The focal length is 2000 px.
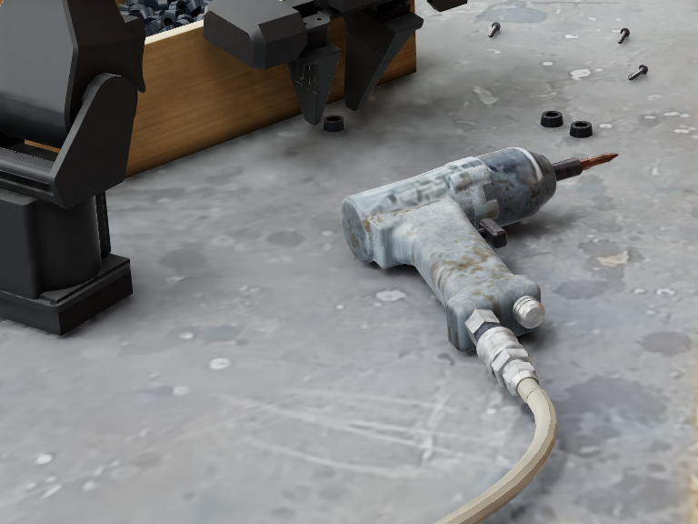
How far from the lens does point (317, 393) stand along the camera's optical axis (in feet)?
3.367

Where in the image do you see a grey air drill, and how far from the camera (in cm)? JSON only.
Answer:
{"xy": [443, 200], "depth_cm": 115.0}

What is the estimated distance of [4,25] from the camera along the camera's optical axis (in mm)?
1074

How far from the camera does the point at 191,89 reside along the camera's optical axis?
1.309 meters

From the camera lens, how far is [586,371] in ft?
3.398

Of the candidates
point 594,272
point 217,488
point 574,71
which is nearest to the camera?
point 217,488

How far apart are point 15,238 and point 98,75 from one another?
9.9cm

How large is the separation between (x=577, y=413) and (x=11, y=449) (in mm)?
281

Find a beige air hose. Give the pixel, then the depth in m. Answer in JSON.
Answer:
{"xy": [529, 463], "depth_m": 0.923}

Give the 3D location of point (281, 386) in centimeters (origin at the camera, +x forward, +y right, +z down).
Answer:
(103.5, -3.5, 6.4)

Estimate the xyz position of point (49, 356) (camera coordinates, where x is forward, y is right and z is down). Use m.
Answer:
(1.075, -0.161, 0.051)

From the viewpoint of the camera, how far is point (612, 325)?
3.550 ft

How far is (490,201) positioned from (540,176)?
36 mm

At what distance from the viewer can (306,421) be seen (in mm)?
1000

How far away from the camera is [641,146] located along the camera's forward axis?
1.311m

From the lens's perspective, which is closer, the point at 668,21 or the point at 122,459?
the point at 122,459

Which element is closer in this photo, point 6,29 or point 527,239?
point 6,29

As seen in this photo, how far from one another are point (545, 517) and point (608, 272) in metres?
0.260

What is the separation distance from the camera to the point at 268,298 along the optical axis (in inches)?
44.41
